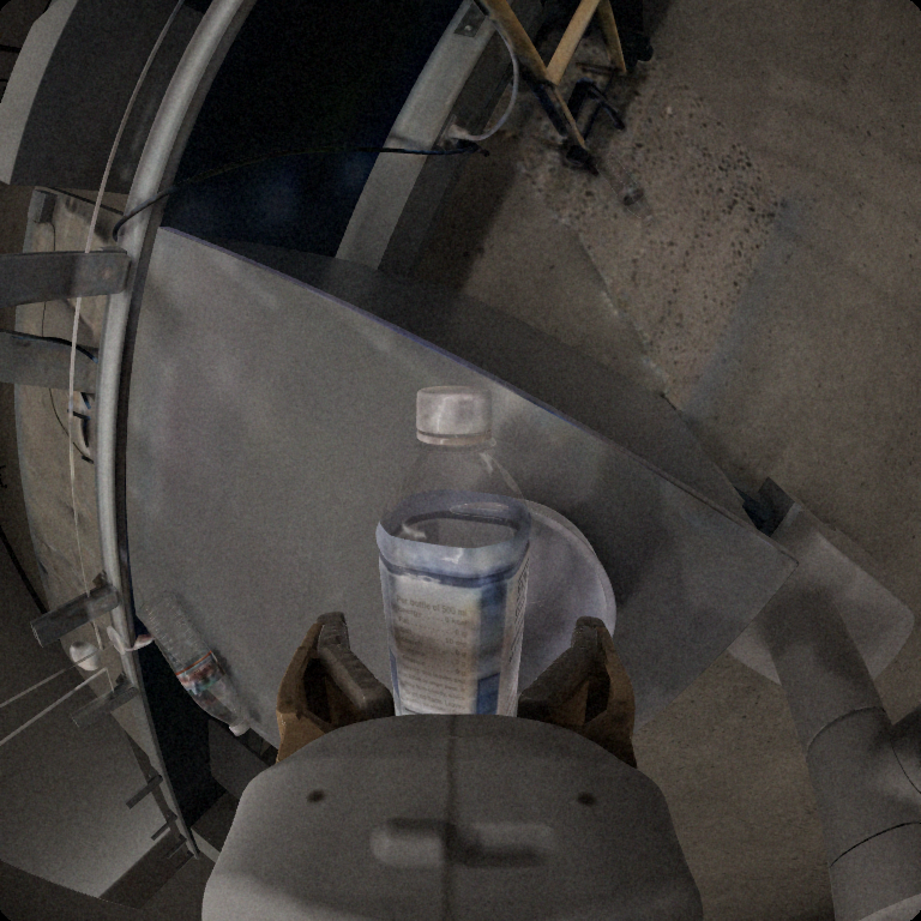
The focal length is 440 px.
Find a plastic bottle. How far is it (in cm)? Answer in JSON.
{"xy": [465, 583], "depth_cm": 16.3}
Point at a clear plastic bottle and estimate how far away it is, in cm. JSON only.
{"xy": [192, 651], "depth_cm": 45.3}
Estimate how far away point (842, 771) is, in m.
0.327
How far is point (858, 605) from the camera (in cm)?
67.4
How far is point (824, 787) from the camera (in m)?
0.340
